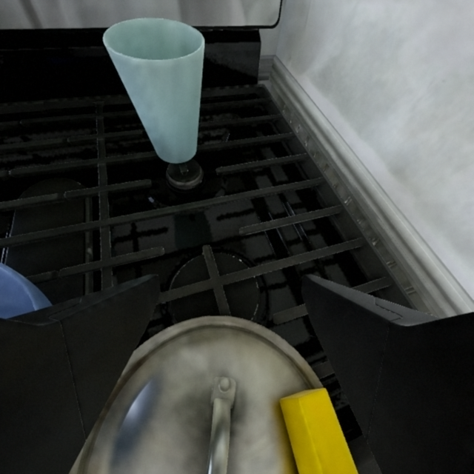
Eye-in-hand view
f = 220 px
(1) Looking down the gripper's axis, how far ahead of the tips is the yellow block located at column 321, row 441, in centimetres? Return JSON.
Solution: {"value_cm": 0.9}
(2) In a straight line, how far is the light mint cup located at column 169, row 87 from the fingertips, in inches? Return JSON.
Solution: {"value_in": 7.8}
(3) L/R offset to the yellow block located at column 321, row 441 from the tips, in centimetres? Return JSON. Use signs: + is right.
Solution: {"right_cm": 5.8}
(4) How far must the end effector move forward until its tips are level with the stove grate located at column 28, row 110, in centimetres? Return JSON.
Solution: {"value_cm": 27.1}
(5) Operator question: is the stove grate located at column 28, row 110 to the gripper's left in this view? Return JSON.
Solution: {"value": true}
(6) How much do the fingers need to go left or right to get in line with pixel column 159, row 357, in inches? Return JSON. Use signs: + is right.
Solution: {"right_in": -2.5}
